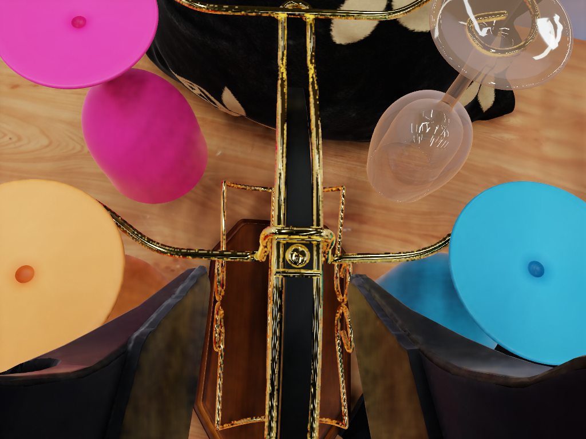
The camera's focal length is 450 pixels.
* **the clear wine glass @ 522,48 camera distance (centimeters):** 21.9
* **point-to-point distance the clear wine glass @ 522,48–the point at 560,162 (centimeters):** 37.9
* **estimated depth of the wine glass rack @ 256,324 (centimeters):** 41.8
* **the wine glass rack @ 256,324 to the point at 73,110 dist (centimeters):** 32.1
